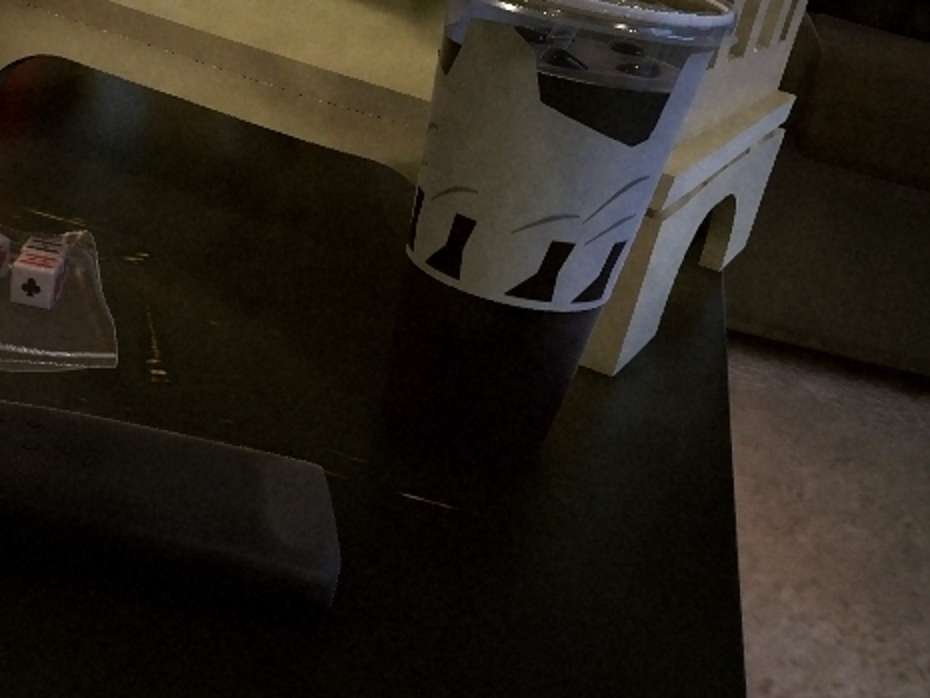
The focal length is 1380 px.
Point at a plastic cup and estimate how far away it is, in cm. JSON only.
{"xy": [581, 137], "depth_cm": 40.8}
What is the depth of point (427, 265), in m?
0.449
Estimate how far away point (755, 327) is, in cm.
176.9
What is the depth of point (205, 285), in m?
0.565
